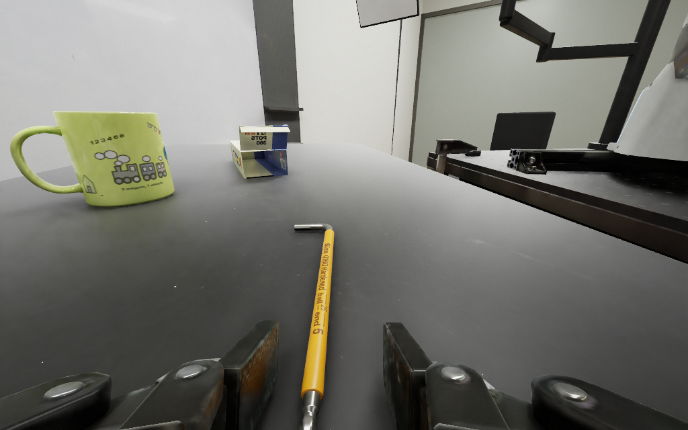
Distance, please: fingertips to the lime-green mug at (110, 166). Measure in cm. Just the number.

30.3

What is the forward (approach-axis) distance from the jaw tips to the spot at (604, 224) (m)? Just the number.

0.165

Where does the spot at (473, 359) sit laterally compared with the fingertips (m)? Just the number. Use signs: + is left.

-0.058

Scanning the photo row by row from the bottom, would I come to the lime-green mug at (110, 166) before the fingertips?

no

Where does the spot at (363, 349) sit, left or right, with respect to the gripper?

right

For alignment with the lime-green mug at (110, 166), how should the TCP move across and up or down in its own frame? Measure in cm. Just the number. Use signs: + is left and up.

(23.4, 11.6)

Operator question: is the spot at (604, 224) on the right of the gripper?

yes

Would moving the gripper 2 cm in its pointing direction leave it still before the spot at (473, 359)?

no

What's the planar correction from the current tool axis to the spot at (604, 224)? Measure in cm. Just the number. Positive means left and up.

(-27.6, 5.7)

